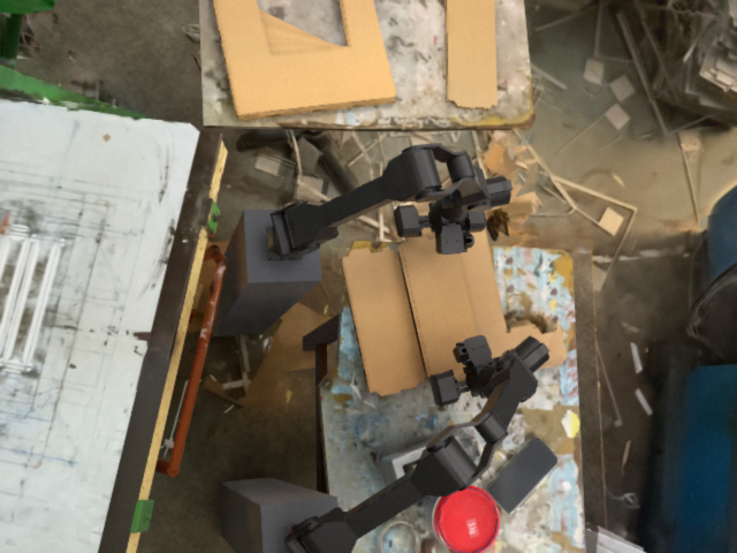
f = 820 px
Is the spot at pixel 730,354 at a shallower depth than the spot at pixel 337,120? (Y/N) N.
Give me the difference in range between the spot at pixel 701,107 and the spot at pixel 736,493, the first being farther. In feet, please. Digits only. 1.9
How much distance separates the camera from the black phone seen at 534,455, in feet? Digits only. 5.8
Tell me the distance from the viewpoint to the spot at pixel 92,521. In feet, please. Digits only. 4.6
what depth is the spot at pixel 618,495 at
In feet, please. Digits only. 8.4
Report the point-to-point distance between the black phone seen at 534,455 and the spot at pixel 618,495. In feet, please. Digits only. 3.2
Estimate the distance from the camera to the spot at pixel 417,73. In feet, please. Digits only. 6.1
